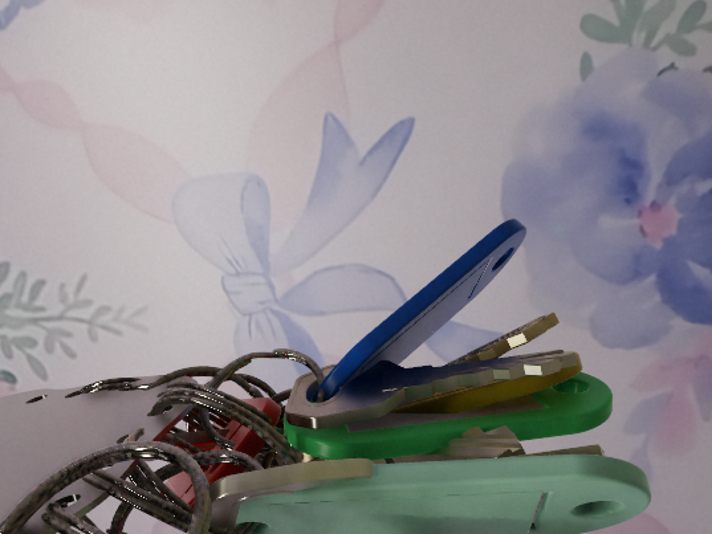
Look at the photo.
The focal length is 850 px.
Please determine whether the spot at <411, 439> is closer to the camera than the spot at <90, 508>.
Nope
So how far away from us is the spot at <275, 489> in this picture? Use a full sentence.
The z-distance from the camera to the spot at <275, 489> is 87 mm.
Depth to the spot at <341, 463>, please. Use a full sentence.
From the look of it, the spot at <341, 463> is 88 mm from the camera.
